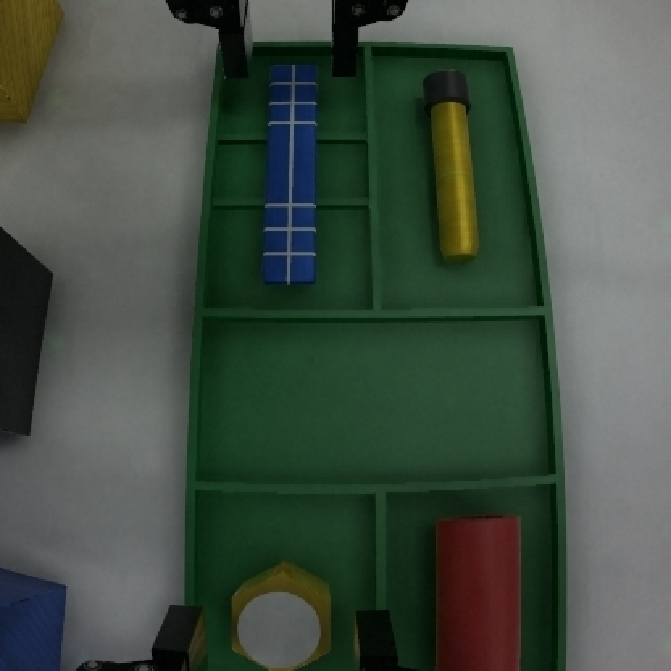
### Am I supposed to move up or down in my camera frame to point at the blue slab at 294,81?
up

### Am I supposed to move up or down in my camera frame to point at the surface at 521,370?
up

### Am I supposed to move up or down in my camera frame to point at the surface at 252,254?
up

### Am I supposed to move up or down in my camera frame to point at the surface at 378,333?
up

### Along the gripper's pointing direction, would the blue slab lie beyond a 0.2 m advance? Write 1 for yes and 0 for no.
0

